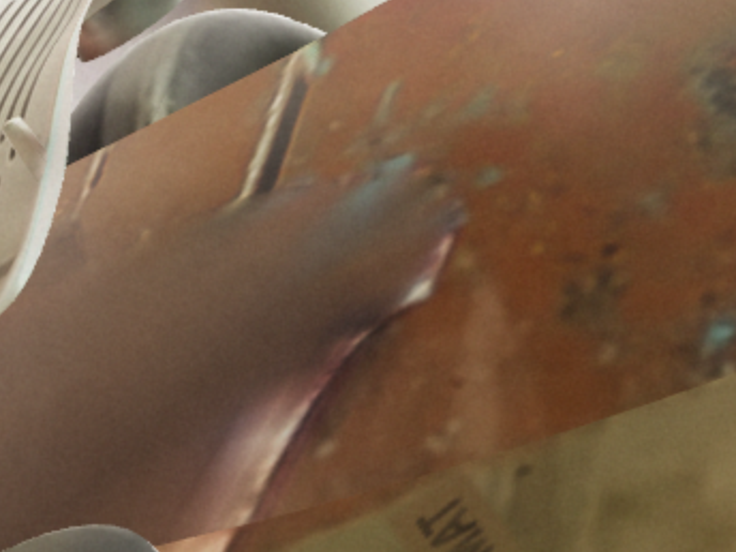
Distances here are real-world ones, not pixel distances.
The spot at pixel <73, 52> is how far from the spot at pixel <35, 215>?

Roughly 3.4 cm.

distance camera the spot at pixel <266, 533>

Roughly 36.9 cm.

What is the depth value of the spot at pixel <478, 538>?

Roughly 32.9 cm.

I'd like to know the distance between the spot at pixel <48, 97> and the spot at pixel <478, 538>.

Roughly 12.9 cm.

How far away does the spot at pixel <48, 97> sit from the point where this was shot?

Roughly 36.9 cm.

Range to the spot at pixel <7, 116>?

Roughly 39.2 cm.

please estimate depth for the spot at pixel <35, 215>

Roughly 35.6 cm.

